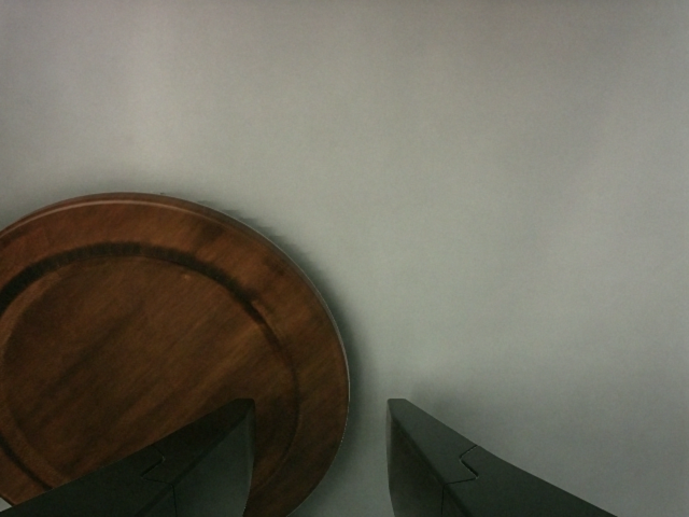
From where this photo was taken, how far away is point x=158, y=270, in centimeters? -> around 15.2 centimeters
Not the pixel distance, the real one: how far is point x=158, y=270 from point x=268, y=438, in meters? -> around 0.047 meters
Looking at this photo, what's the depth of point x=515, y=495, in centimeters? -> around 9.7 centimeters
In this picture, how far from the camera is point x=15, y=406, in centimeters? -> around 16.4 centimeters
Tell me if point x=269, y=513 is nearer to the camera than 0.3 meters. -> yes
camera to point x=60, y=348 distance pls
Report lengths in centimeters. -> around 15.9 centimeters
